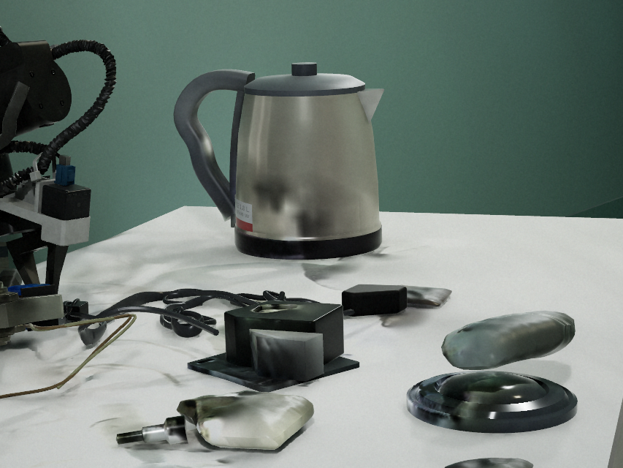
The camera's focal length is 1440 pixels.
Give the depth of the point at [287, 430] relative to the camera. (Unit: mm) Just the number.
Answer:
968
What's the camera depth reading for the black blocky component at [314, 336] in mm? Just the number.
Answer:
1114
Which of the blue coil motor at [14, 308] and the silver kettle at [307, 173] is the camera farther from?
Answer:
silver kettle
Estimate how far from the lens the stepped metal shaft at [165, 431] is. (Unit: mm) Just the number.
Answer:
975
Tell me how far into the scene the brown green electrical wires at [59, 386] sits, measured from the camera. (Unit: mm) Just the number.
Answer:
1086
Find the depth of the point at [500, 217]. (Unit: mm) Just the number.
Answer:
1806
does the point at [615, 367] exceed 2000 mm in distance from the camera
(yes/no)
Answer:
no
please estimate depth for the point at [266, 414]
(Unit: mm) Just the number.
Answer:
974
